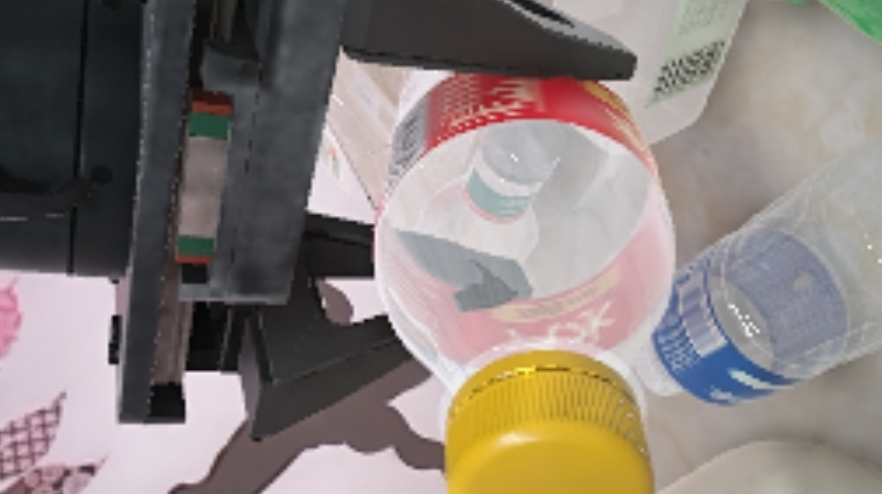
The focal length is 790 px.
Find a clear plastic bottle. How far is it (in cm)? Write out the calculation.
Position in the image: (778, 310)
Edges: (776, 199), (854, 357)
Size in the image = √((854 - 776)² + (357 - 199)²) = 176 px
Physical size ≈ 6.0 cm
Depth = focal length · physical size / size in the image = 790 · 6.0 / 176 = 26.9 cm
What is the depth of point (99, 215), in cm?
13.2
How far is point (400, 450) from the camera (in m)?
0.674
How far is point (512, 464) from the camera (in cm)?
10.5
